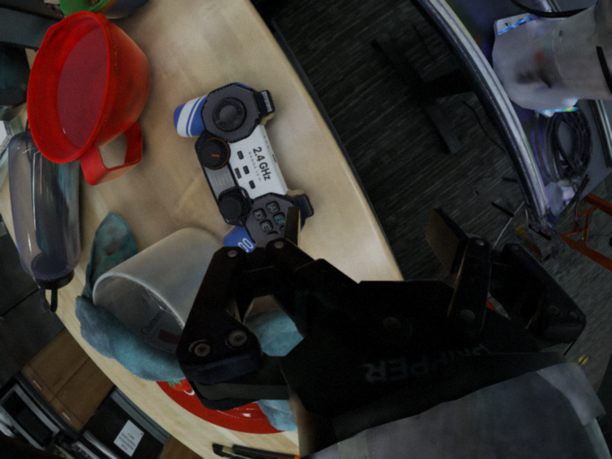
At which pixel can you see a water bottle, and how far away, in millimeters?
[40,244], 219 millimeters

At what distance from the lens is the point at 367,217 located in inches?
10.07

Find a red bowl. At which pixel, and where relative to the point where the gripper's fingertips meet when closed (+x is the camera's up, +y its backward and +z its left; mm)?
(72,66), offset (160, -18, 275)

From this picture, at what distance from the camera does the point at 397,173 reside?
1.18 meters

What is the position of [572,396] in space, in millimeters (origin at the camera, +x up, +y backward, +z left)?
(-27, -25, -43)

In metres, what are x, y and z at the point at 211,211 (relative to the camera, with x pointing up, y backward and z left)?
(0.018, -0.270, 0.094)

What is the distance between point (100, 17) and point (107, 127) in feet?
0.32

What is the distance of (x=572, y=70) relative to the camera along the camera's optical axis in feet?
0.59

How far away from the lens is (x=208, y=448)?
477 mm

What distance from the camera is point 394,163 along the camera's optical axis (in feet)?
3.82

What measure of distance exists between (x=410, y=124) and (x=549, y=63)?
928mm

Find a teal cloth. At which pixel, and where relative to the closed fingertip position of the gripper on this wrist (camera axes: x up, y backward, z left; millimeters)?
(94, 326), offset (-85, -3, 201)

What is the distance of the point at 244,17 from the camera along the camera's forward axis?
20.0 cm

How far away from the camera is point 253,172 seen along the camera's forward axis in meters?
0.21

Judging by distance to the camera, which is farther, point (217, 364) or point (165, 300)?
point (165, 300)

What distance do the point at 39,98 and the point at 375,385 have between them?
36.0 cm

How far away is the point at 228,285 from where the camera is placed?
9.1 centimetres

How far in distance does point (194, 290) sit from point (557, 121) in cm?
57.2

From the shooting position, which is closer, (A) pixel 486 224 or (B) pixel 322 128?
(B) pixel 322 128

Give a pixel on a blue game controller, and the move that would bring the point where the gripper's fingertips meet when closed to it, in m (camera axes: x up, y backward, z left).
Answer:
[236,153], offset (0.050, -0.041, 0.088)
